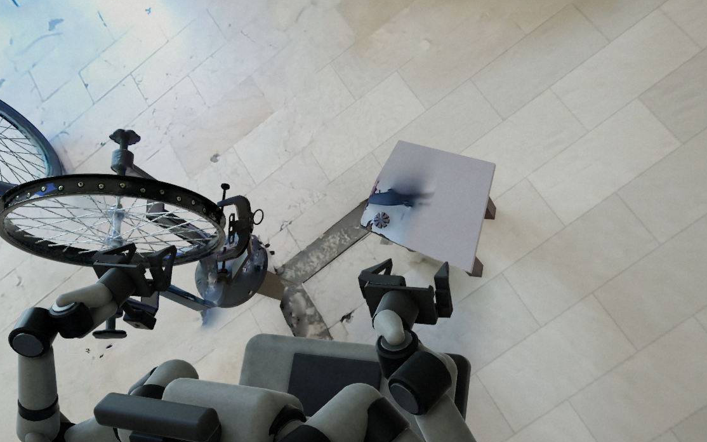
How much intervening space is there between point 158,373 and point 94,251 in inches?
18.36

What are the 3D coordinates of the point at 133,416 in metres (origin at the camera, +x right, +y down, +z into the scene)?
(-0.285, 0.254, 0.946)

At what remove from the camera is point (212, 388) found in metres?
1.085

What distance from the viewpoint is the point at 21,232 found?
145.8 centimetres

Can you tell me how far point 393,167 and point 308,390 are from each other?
0.493 meters

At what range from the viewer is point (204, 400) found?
1.077 meters

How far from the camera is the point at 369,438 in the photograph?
1.084 metres

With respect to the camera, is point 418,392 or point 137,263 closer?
point 418,392

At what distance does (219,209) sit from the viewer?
1.411m

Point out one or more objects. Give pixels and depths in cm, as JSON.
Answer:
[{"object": "grey topped low stool", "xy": [452, 187], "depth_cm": 147.0}]

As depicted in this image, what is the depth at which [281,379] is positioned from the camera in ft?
4.972

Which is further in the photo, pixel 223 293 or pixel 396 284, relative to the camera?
pixel 223 293

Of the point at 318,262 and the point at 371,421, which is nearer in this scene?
the point at 371,421

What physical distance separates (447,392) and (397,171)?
0.462 m

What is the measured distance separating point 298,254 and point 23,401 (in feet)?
2.439

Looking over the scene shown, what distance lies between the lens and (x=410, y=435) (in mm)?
1092

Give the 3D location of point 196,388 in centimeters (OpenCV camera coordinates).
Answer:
(-23.6, 25.1, 109.4)

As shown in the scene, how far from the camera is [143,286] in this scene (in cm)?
124.7
